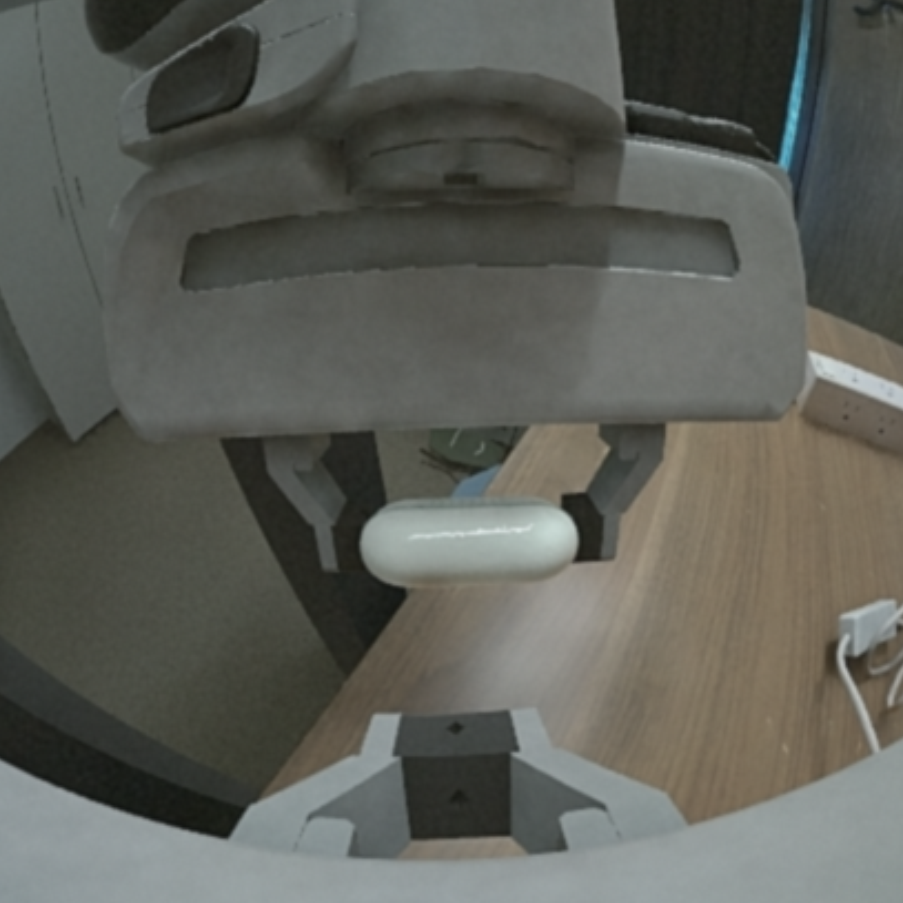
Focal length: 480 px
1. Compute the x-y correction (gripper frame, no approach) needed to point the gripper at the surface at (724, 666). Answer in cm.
14.5 centimeters right / 5.4 centimeters down.
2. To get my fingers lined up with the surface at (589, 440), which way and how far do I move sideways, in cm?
10.0 centimeters right.
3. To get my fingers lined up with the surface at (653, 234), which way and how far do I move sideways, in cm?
4.8 centimeters right.
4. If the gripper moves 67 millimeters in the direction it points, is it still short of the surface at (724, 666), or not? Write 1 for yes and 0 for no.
1
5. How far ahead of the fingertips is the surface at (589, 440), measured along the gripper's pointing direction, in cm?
About 26.7 centimeters.
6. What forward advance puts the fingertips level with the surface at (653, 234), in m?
About 0.019 meters.
